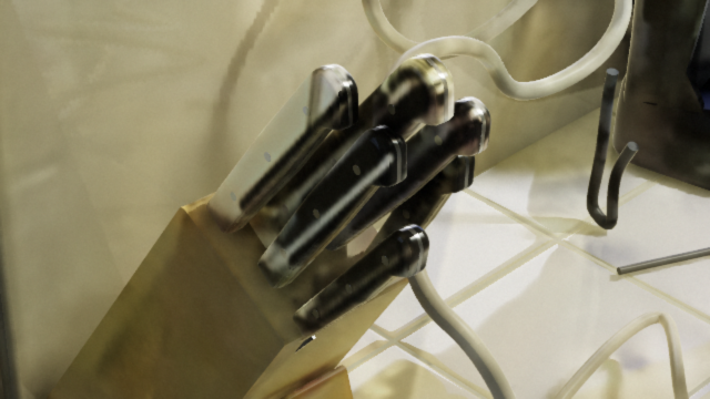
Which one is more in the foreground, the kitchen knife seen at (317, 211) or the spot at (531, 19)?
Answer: kitchen knife seen at (317, 211)
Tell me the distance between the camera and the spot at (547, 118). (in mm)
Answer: 1207
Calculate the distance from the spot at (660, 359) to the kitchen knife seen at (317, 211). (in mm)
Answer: 356
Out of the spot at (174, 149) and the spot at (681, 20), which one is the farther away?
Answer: spot at (681, 20)
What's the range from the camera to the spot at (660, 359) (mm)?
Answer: 1009
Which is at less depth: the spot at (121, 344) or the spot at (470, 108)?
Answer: spot at (470, 108)
